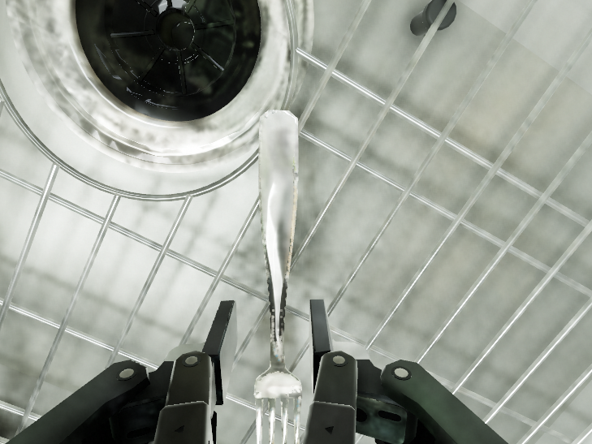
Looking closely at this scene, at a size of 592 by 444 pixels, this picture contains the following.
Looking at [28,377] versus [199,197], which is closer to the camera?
[199,197]

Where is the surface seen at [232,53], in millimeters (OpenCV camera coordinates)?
(-30, -80, 175)

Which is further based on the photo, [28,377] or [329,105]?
[28,377]

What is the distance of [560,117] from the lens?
0.175 m

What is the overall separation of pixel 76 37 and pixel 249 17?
0.261ft

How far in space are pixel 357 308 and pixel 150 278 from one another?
0.357ft

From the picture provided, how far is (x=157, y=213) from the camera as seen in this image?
0.185m

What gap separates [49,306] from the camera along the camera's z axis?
0.652 feet

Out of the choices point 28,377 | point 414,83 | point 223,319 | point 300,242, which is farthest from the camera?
point 28,377

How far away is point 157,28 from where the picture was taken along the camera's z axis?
6.99 inches

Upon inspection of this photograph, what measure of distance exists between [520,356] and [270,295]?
0.164m

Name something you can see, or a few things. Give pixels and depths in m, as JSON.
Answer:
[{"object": "fork", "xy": [273, 203], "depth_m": 0.146}, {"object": "metal sink grid", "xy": [434, 12], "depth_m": 0.137}]

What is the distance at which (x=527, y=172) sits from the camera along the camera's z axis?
18.3cm

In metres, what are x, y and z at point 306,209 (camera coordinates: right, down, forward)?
(0.005, -0.006, 0.186)

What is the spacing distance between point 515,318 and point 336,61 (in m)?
0.145

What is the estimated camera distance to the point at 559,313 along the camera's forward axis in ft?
0.689

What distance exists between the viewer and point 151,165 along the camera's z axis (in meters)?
0.179

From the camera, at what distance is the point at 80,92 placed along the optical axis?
0.557 feet
